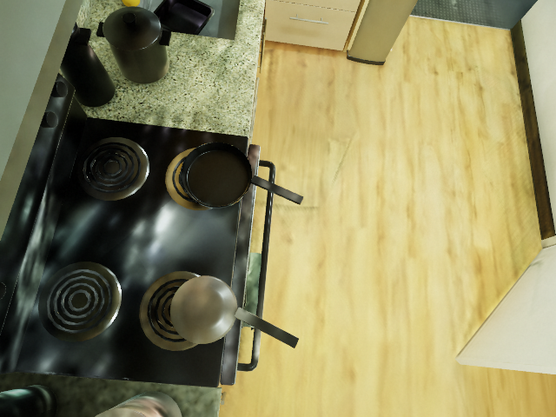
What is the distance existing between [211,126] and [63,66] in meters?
0.446

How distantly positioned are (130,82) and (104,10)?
326mm

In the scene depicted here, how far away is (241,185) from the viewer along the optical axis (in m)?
1.151

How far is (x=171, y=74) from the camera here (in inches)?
51.65

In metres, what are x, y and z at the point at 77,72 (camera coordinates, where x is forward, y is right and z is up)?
(1.097, -0.575, 0.390)

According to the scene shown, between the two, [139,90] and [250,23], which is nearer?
[139,90]

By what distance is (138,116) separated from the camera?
1.246m

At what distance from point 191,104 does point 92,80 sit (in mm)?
301

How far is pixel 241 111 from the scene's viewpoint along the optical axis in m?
1.291

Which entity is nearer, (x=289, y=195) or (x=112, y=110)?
(x=289, y=195)

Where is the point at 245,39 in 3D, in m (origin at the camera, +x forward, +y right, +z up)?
(1.391, -0.119, 0.616)

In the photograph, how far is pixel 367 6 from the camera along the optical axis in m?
2.081

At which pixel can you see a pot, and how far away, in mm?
(121,32), 1129 mm

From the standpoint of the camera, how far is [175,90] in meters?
1.292

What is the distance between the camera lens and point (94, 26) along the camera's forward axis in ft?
4.413

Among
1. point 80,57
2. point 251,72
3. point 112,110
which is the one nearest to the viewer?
point 80,57

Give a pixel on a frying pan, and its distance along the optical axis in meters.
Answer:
(208,183), 1.142 meters

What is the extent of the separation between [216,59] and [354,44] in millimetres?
1297

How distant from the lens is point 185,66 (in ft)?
4.356
